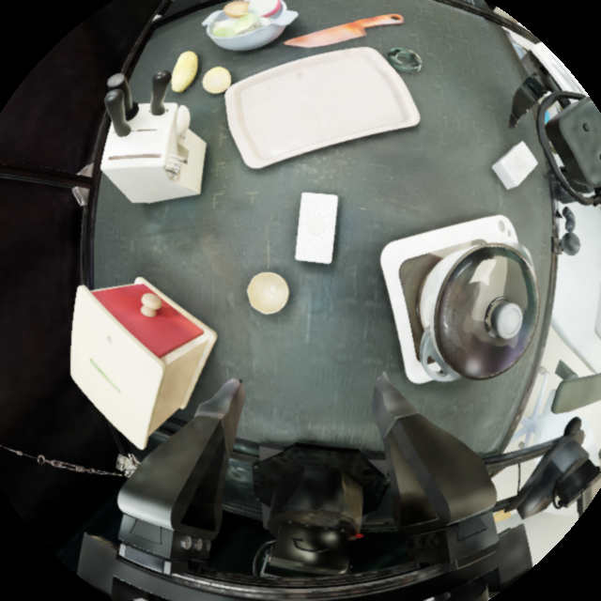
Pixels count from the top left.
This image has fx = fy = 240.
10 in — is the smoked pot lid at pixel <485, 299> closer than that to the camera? yes
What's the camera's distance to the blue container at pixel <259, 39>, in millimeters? I'd estimate 190 mm.
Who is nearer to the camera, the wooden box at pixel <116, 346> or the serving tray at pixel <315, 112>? Looks like the wooden box.
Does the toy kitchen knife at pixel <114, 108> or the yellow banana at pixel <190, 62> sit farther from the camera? That's the yellow banana.
